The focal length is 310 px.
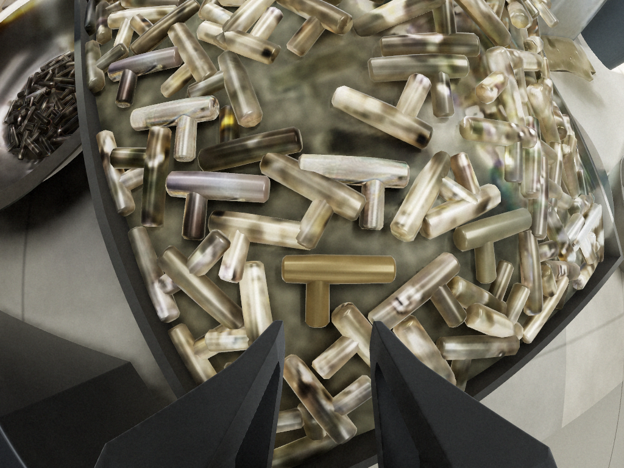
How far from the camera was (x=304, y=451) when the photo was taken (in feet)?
0.403

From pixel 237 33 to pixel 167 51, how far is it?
0.128 feet

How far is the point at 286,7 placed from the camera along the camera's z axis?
133 millimetres

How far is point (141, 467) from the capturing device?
0.033m

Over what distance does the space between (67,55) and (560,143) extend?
0.677m

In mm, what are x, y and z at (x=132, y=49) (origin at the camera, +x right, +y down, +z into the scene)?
(-103, -106, 137)

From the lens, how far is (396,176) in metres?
0.127

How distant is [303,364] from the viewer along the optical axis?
13.4 centimetres

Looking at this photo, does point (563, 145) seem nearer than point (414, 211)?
No

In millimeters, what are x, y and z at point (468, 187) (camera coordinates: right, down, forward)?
(73, -22, 132)

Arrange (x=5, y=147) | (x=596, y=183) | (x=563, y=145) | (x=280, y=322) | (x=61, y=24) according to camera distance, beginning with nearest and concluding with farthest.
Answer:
1. (x=280, y=322)
2. (x=563, y=145)
3. (x=596, y=183)
4. (x=5, y=147)
5. (x=61, y=24)

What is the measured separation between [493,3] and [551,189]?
0.108 metres

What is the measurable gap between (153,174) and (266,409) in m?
0.111

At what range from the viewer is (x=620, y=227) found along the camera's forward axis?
0.464 meters

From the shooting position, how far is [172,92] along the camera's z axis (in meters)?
0.143

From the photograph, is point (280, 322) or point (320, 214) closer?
point (280, 322)

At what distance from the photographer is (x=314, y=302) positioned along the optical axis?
0.422 feet
